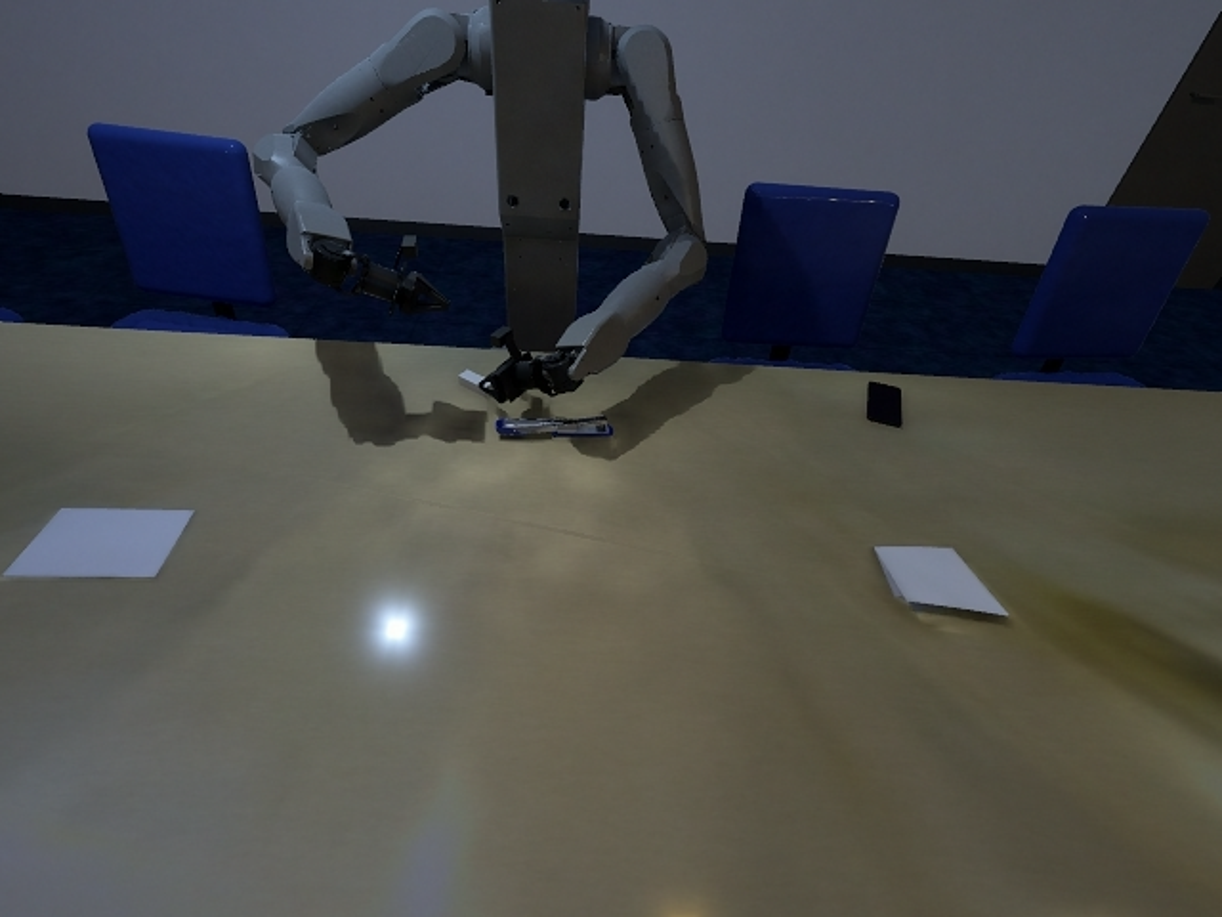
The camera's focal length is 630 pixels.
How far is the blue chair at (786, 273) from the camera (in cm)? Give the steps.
Real span: about 44.0 cm
Edge pixels: (733, 262), (872, 292)
Apparent span = sqrt((872 - 733)^2 + (292 - 262)^2) = 142 px
Distance from the camera = focal length * real span / apparent span = 630 * 44.0 / 142 = 195.2 cm
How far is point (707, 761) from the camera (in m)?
0.836
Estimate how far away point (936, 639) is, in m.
1.003
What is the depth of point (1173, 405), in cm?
155.0
